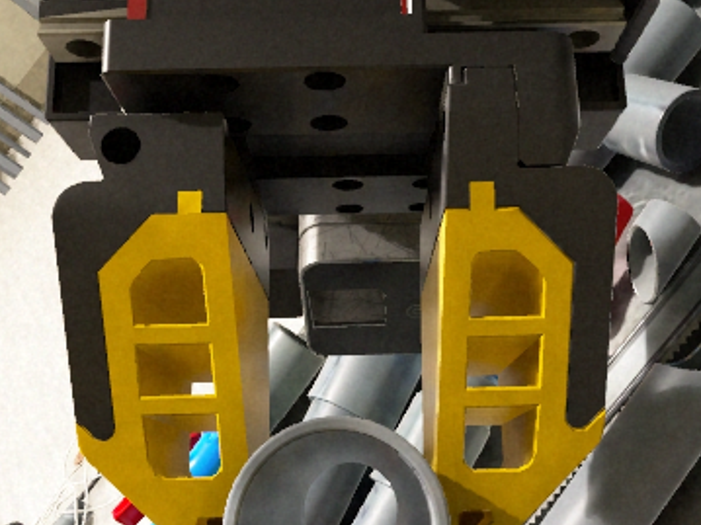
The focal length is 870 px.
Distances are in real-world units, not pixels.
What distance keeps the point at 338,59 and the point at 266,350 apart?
0.066 meters

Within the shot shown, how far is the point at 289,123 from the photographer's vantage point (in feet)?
0.479

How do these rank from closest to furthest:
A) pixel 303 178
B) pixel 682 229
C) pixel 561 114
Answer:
1. pixel 561 114
2. pixel 303 178
3. pixel 682 229

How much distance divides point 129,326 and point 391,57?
5.5 cm

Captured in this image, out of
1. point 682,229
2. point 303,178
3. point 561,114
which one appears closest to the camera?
point 561,114

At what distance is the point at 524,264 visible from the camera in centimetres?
13.1

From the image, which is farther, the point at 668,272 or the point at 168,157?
the point at 668,272

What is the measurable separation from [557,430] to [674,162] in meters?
0.247

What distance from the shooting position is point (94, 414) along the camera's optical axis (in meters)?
0.131

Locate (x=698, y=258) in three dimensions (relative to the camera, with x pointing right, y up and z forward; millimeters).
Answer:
(126, 1, 314)

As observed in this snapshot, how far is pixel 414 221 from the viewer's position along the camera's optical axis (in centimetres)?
21.6

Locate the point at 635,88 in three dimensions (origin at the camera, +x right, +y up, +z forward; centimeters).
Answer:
(11.5, 7.0, 35.0)

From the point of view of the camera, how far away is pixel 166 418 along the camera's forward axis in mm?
136

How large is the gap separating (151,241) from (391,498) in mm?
220

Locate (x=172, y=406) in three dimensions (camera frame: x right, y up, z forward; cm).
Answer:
(-2.7, -2.2, 13.1)

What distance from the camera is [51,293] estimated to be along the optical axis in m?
1.687

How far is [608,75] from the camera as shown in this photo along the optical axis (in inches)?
6.15

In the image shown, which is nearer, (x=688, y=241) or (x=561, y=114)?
(x=561, y=114)

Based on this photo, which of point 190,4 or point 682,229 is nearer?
point 190,4

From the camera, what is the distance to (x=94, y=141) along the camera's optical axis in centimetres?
13.1

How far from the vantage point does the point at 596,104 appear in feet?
0.500

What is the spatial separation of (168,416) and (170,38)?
0.056m

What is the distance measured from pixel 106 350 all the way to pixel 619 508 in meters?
0.189
